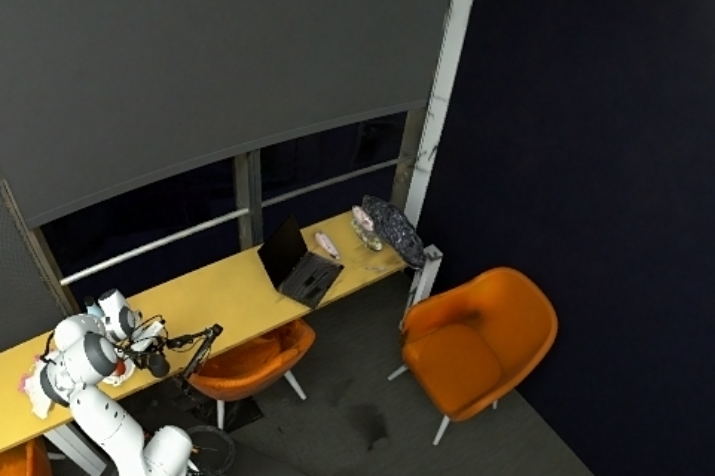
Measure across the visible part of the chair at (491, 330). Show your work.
Actual size ~ 74.7 cm
Edge pixels: (419, 381), (543, 294)
Apparent size = sqrt((543 - 419)**2 + (381 - 294)**2) = 151 px
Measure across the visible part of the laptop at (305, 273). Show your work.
Actual size ~ 35.3 cm
Edge pixels: (269, 236), (325, 294)
Apparent size = sqrt((325 - 269)**2 + (294 - 236)**2) = 81 px
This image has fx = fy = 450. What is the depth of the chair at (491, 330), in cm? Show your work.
Depth = focal length * actual size / apparent size = 450 * 74.7 / 151 = 222.6 cm
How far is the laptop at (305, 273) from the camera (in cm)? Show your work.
Depth = focal length * actual size / apparent size = 450 * 35.3 / 81 = 196.1 cm
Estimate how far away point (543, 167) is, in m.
1.87
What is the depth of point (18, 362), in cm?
156.1
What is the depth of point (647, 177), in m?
1.45
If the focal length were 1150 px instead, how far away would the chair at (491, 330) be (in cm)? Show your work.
Depth = focal length * actual size / apparent size = 1150 * 74.7 / 151 = 568.9 cm
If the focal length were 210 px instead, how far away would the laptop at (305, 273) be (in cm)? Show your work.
Depth = focal length * actual size / apparent size = 210 * 35.3 / 81 = 91.5 cm
